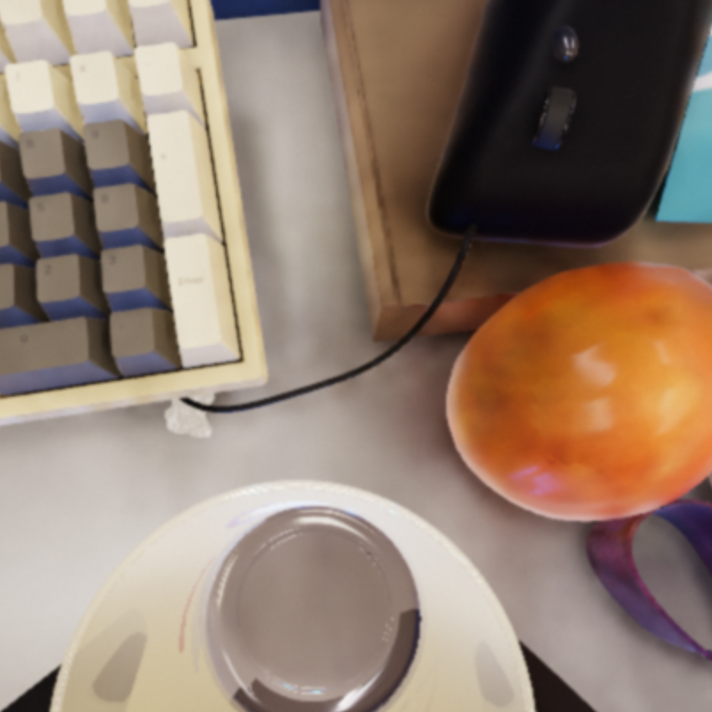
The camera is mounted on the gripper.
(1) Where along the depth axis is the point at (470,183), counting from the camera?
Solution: I'd estimate 0.142 m.
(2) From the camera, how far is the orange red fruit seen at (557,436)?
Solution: 0.103 m from the camera.
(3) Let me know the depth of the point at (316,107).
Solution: It's about 0.221 m away.
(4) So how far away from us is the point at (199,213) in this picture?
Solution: Around 0.137 m.
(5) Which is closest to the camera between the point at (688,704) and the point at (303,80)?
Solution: The point at (688,704) sits closer.
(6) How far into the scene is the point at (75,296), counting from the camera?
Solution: Somewhere near 0.128 m.
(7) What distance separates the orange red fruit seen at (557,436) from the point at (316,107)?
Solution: ~0.185 m
